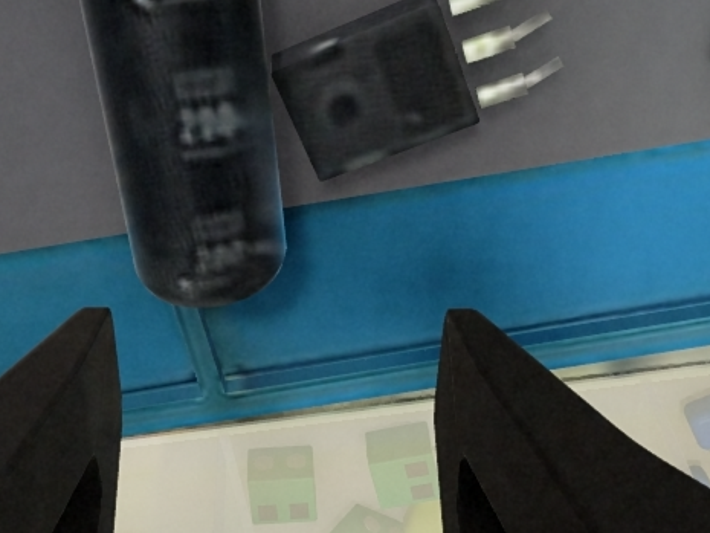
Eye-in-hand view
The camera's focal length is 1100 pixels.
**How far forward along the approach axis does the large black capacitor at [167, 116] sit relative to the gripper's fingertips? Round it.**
0.02m

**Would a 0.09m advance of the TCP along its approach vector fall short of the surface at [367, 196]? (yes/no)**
no

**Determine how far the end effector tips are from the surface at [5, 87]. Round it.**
0.05m

